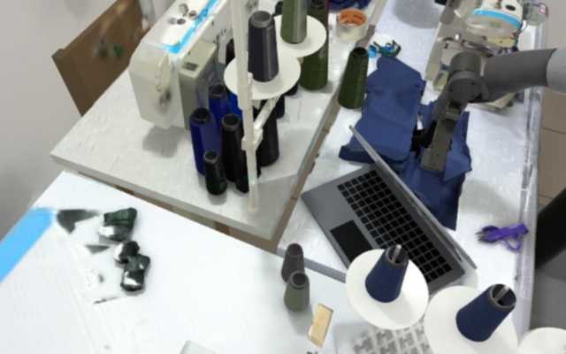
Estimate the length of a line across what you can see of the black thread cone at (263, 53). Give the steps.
Real span ≈ 11.5 cm
Edge pixels: (263, 10), (263, 82)
Span in the image = 82 − 10 = 72 px
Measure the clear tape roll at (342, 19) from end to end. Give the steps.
Real span ≈ 8.8 cm
Edge pixels: (336, 22), (366, 27)
Span in the image = √((366 − 336)² + (27 − 22)²) = 30 px
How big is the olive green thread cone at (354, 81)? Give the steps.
Real span ≈ 16.1 cm
Edge pixels: (348, 108), (363, 47)
Span in the image = √((363 − 348)² + (108 − 47)²) = 63 px
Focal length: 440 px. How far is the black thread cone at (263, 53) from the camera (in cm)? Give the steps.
Depth = focal length × real span / span in the image = 440 × 11.5 / 72 = 70.3 cm
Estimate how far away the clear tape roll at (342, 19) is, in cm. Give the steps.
Depth = focal length × real span / span in the image = 440 × 8.8 / 30 = 129.1 cm
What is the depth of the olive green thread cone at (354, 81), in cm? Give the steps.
Depth = focal length × real span / span in the image = 440 × 16.1 / 63 = 112.4 cm
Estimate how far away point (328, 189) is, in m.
0.99
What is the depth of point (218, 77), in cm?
103.7
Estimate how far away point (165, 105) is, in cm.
94.1
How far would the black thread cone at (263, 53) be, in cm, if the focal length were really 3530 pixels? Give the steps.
Depth = focal length × real span / span in the image = 3530 × 11.5 / 72 = 563.8 cm
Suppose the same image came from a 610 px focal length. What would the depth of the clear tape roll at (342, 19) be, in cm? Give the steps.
Depth = focal length × real span / span in the image = 610 × 8.8 / 30 = 178.9 cm
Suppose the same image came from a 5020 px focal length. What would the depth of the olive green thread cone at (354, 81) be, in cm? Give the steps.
Depth = focal length × real span / span in the image = 5020 × 16.1 / 63 = 1282.9 cm
